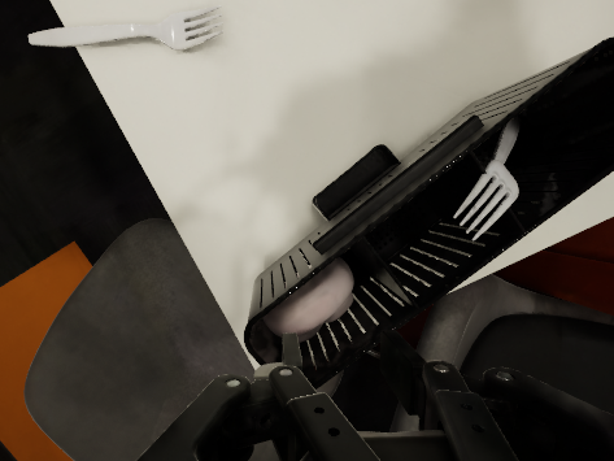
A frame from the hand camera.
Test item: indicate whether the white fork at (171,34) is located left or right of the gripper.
From what I can see, left.
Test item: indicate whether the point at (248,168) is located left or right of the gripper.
From what I can see, left.
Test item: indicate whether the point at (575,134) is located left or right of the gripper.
From what I can see, right.
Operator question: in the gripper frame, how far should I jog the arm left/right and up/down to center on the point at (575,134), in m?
It's 0.174 metres right and 0.116 metres up in the gripper's frame.
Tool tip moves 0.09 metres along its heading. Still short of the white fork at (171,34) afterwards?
yes
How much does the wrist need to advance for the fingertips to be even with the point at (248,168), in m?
0.146 metres from the fingertips.
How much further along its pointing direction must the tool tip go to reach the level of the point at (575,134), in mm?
83 millimetres.
